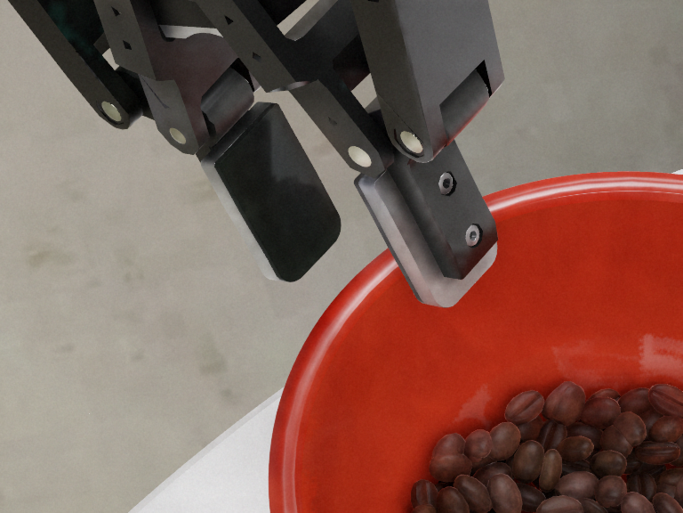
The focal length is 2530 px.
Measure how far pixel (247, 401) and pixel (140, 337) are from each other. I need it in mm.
Approximately 79mm
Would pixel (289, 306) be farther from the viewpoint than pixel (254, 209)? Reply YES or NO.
YES
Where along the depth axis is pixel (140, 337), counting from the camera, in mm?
Approximately 1503mm
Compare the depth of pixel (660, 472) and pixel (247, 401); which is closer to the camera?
Pixel (660, 472)
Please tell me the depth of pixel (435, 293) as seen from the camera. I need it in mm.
Approximately 528mm
